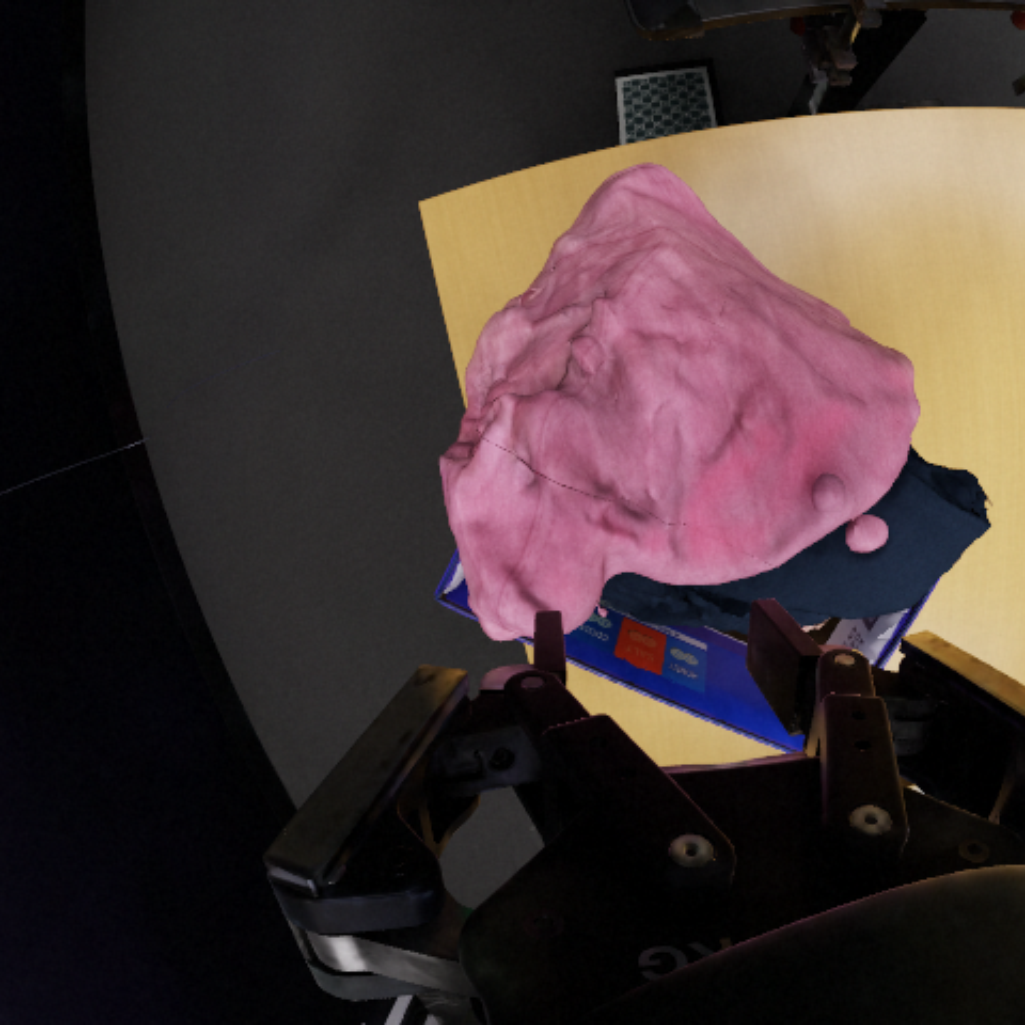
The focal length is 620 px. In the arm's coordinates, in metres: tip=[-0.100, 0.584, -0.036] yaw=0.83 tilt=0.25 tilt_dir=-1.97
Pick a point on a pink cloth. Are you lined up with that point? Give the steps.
Pink cloth: at (643, 340)
Going straight down, the gripper lands at: (665, 557)
Error right in the picture: about -0.010 m
Error up in the picture: about 0.078 m
Picture right, in the arm's axes = (cos(yaw), sin(yaw)) = (cos(0.83), sin(0.83)) = (0.675, 0.738)
Picture up, in the arm's axes = (-sin(yaw), cos(yaw)) = (-0.738, 0.675)
Move = error right * picture right + error up * picture up = -0.010 * (0.675, 0.738) + 0.078 * (-0.738, 0.675) = (-0.064, 0.045) m
Goal = tip + move = (-0.100, 0.584) + (-0.064, 0.045) = (-0.164, 0.629) m
Distance to move = sqrt((-0.064)^2 + 0.045^2) = 0.078 m
Lined up (within 0.02 m)? 0.078 >= 0.02, so no
